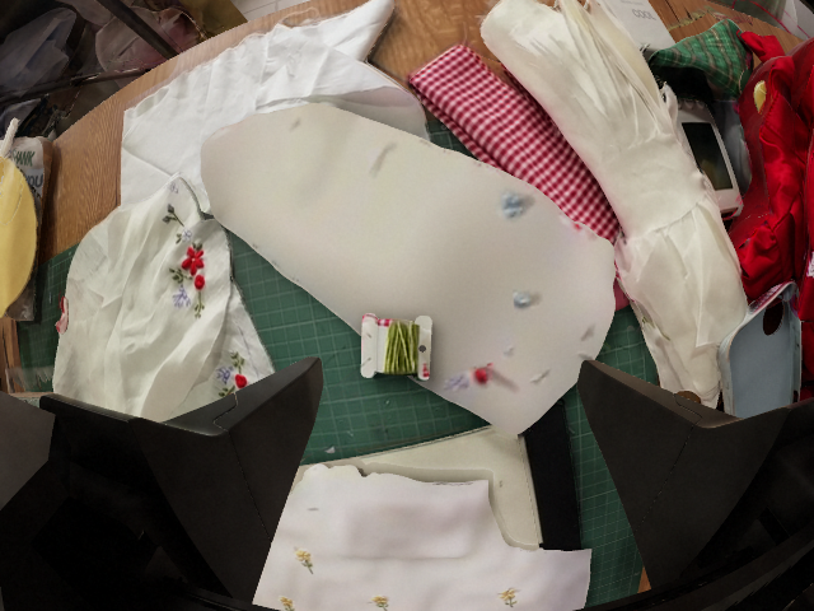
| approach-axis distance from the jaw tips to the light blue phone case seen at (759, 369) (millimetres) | 46 |
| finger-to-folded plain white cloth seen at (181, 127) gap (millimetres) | 277 |
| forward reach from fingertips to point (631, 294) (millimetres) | 76 |
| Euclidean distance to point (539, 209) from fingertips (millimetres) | 129 |
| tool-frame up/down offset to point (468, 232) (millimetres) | up by 31 |
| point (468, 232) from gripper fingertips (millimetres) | 110 |
